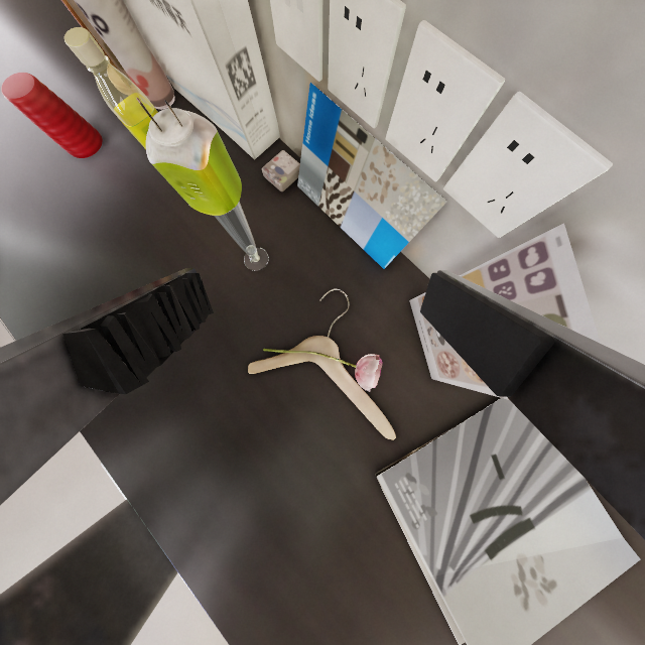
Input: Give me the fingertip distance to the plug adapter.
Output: 17.8 cm.
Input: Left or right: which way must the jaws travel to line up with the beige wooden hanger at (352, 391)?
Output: Right.
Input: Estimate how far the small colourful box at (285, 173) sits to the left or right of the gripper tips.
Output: Left 6.6 cm.
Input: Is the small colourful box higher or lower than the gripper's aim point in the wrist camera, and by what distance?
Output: Up 8.3 cm.
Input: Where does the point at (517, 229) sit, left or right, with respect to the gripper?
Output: Right.
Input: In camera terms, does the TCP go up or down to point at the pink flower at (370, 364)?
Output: Down.
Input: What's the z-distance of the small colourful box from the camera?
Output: 36.1 cm.
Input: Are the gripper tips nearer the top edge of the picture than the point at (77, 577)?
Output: Yes.
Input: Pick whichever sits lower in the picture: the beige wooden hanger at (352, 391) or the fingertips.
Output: The beige wooden hanger at (352, 391).
